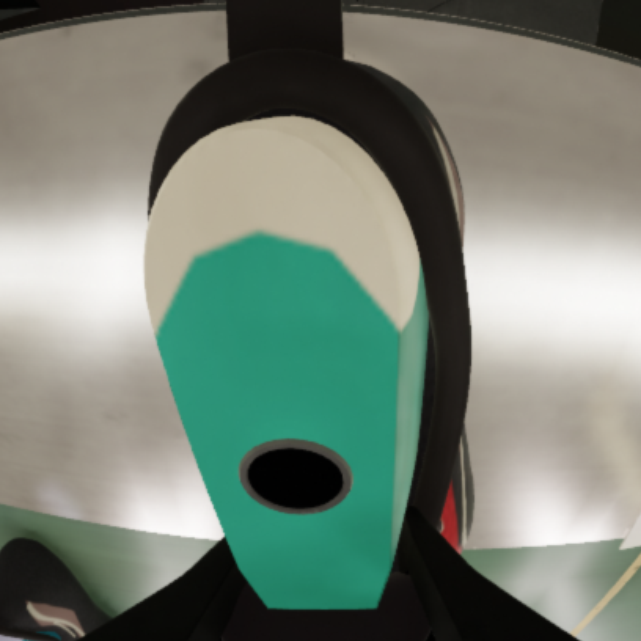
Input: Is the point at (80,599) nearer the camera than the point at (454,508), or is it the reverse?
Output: the point at (454,508)
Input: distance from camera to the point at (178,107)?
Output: about 0.053 m
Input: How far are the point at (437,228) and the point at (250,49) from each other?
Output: about 0.033 m
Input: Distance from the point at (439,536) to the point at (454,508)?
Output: about 0.040 m
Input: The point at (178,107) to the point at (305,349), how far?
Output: about 0.032 m
